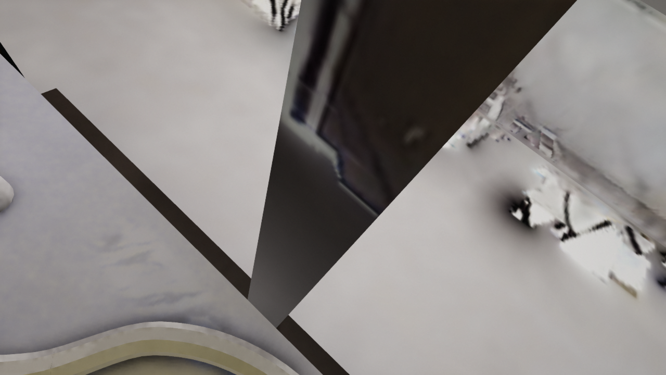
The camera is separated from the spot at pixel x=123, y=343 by 6.7 cm.
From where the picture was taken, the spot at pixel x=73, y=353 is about 6.3 cm away.
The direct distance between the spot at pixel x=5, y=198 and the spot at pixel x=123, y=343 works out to 5.1 cm.
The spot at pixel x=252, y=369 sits 7.2 cm from the camera.
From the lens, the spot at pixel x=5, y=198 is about 8.1 cm away.
